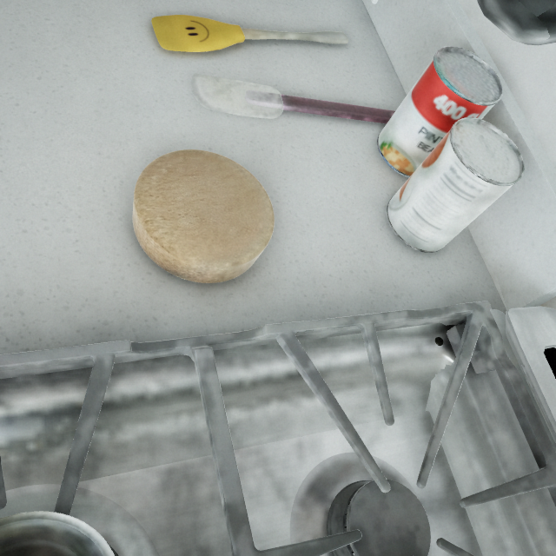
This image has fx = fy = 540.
At what distance from the camera does the spatula at pixel (x=249, y=96) appear? (in cm) Roughly is fine. Don't use digits. -> fifty-five centimetres
From this vantage point, how far off is the white label can at pixel (x=463, y=162)? (in cm) Roughly is fine. Don't use digits. -> forty-four centimetres
What's the camera-distance offset of the yellow headed utensil at pixel (x=210, y=30) beyond the surface at (x=100, y=189)? (in cm) Roughly is fine. Don't use digits. -> thirteen centimetres
